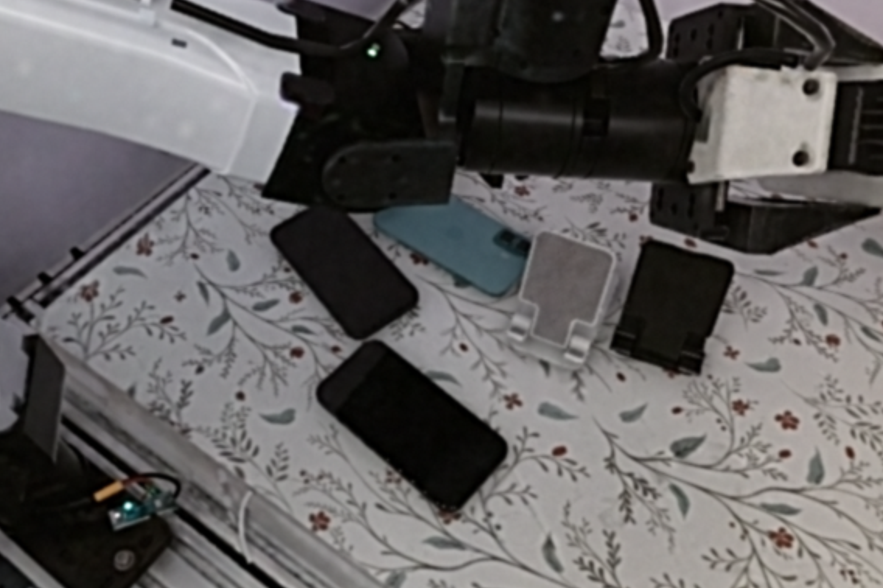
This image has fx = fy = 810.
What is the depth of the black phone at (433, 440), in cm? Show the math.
Actual size ≈ 14.8 cm
Edge pixels: (343, 361), (483, 484)
Size in pixels = sqrt((483 - 343)^2 + (484 - 361)^2) = 186 px
Depth = focal length * actual size / size in pixels = 810 * 14.8 / 186 = 64.5 cm
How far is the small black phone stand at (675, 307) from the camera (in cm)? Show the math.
Actual size ≈ 6.9 cm
Edge pixels: (628, 292), (716, 320)
Size in pixels = sqrt((716 - 628)^2 + (320 - 292)^2) = 92 px
Depth = focal length * actual size / size in pixels = 810 * 6.9 / 92 = 60.8 cm
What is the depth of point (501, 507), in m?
0.583
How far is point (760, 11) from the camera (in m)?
0.357
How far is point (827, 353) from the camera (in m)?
0.664
